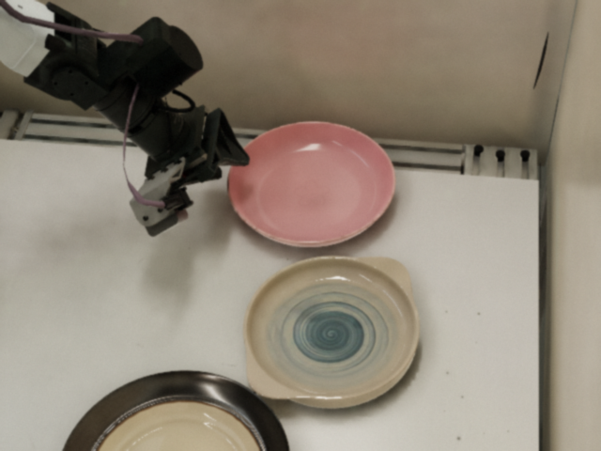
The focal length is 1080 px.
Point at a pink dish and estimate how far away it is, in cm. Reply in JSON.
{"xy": [317, 163], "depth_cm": 134.1}
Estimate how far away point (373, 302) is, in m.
1.187
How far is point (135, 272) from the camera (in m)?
1.244
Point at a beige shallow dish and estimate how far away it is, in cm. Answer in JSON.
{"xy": [336, 341], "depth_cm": 115.4}
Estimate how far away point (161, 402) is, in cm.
110.3
